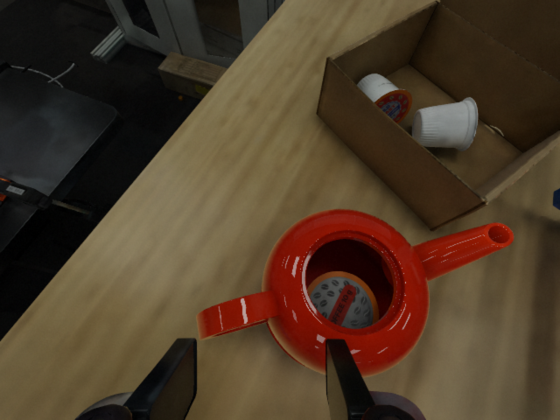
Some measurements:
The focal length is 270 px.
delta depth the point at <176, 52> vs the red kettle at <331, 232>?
1.196 metres.
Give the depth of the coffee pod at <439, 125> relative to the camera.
0.251 metres.
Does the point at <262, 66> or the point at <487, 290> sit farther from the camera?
the point at <262, 66>
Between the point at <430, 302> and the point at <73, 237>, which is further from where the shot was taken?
It would be the point at <73, 237>.
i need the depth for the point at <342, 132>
0.279 metres.
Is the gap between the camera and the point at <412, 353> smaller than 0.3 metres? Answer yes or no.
yes
